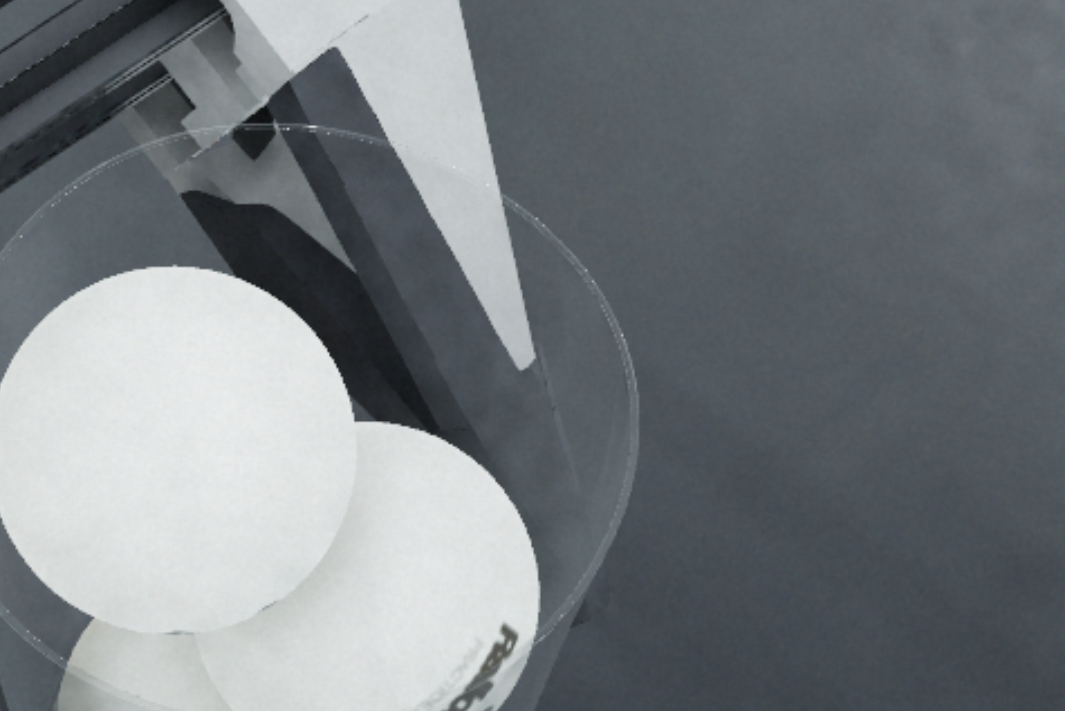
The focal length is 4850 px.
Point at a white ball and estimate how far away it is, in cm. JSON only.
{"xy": [151, 407], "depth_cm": 50.0}
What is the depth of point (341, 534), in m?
0.530
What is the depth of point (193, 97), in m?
0.593
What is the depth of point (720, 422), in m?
0.733
